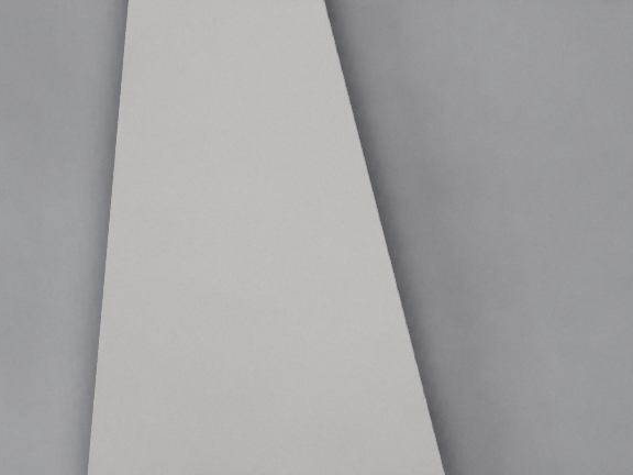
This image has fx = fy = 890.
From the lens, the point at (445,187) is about 105 mm away.
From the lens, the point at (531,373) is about 113 mm away.
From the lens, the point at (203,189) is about 101 mm away.
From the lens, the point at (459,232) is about 107 mm away.
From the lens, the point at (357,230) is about 102 mm away.
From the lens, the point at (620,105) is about 101 mm away.
